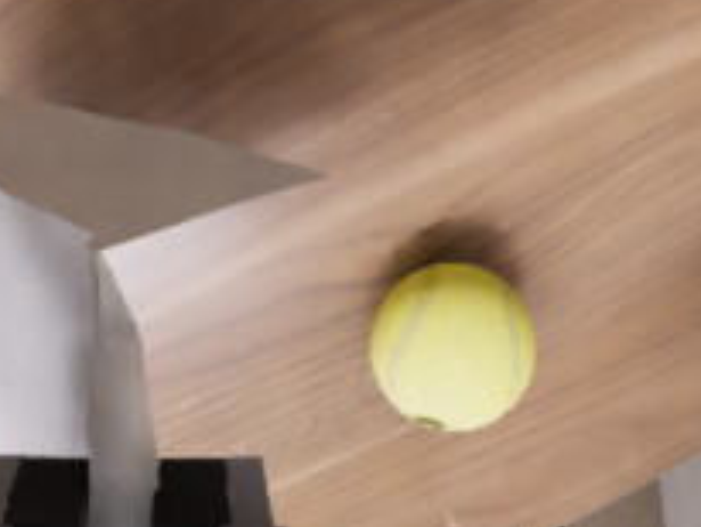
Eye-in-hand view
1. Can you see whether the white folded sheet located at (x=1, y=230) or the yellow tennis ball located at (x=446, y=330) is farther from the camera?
The yellow tennis ball
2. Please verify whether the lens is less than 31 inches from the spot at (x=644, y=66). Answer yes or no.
Yes
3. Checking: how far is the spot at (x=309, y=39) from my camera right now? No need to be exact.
11 inches
